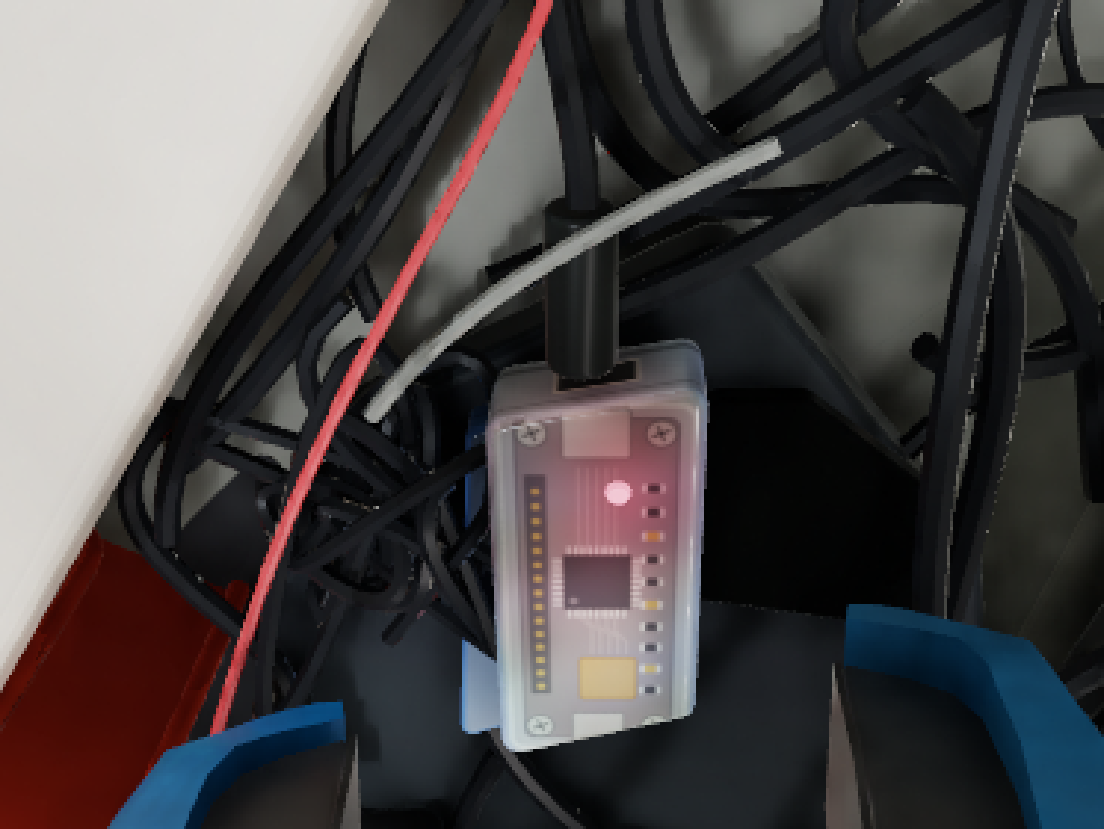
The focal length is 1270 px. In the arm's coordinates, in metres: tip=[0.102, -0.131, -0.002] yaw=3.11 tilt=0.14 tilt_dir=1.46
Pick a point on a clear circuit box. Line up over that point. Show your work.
Clear circuit box: at (596, 525)
Going straight down, the gripper lands at: (602, 538)
Error right in the picture ≈ -0.001 m
Error up in the picture ≈ 0.003 m
Picture right, in the arm's axes = (cos(yaw), sin(yaw)) = (cos(3.11), sin(3.11)) = (-1.000, 0.032)
Picture up, in the arm's axes = (-sin(yaw), cos(yaw)) = (-0.032, -1.000)
Move = error right · picture right + error up · picture up = -0.001 · (-1.000, 0.032) + 0.003 · (-0.032, -1.000) = (0.001, -0.003) m
Goal = tip + move = (0.102, -0.131) + (0.001, -0.003) = (0.103, -0.134) m
Length of the move = √(0.001² + (-0.003)²) = 0.003 m
Lined up already (within 0.02 m)? 0.003 < 0.02, so yes
